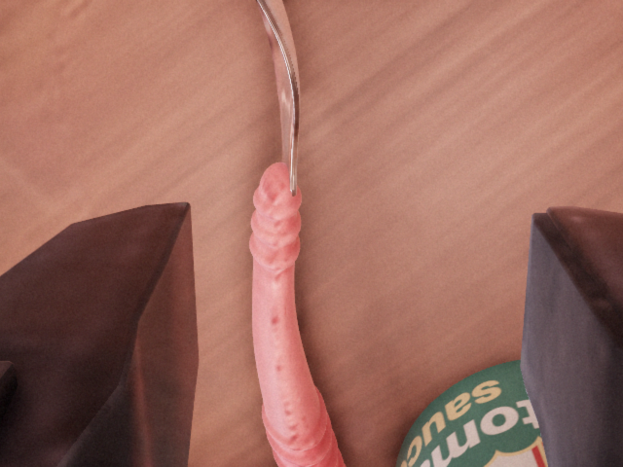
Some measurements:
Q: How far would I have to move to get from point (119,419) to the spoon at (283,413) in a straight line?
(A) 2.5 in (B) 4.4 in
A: (B)
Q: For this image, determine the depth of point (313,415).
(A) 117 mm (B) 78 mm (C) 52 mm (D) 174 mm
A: (D)
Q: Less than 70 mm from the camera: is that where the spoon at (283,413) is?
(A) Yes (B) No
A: (B)
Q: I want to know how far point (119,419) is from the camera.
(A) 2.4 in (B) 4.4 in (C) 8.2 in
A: (A)
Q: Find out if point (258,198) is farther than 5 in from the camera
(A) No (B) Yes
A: (B)
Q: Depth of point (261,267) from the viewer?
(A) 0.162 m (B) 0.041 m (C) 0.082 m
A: (A)
